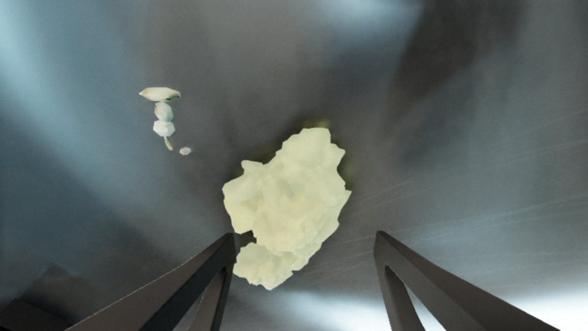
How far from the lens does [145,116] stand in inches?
4.18

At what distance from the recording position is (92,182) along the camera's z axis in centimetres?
11.1

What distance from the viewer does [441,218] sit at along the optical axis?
0.433 feet

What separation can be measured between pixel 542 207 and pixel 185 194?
17.9cm

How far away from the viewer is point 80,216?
114mm

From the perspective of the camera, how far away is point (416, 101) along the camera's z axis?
10.5 centimetres

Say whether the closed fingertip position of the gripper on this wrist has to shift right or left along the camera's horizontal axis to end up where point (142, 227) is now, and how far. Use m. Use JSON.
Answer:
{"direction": "left", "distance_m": 0.089}

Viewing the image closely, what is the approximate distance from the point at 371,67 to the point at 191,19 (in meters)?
0.07

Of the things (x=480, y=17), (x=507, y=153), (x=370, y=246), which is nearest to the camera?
(x=480, y=17)

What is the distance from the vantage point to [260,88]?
0.11 metres

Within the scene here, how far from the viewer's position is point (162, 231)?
137 millimetres

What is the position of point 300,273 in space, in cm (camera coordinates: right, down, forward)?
(0.5, 7.5, 16.3)

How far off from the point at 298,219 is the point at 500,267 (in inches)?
4.50

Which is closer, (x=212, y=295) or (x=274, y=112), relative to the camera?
(x=212, y=295)

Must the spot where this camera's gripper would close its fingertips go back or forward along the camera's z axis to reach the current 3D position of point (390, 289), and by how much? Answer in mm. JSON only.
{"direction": "back", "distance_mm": 19}

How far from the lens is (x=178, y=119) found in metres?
0.11

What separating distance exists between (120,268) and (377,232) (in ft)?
0.45

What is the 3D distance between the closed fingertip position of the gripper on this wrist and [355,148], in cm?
5.6

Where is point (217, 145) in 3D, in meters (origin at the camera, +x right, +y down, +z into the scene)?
(-0.040, -0.011, 0.124)

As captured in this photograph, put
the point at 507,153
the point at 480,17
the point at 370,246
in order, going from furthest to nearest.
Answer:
the point at 370,246 → the point at 507,153 → the point at 480,17

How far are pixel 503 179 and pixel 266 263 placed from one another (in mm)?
131

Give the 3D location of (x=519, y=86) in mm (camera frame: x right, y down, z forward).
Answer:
(86, -30, 89)

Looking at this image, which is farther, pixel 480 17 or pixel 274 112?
pixel 274 112

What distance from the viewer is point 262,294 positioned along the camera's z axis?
0.16m

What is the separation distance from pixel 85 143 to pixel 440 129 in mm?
159

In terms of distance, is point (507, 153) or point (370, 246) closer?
point (507, 153)

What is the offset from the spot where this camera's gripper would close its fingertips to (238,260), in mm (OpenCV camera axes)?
(-40, 23, 36)
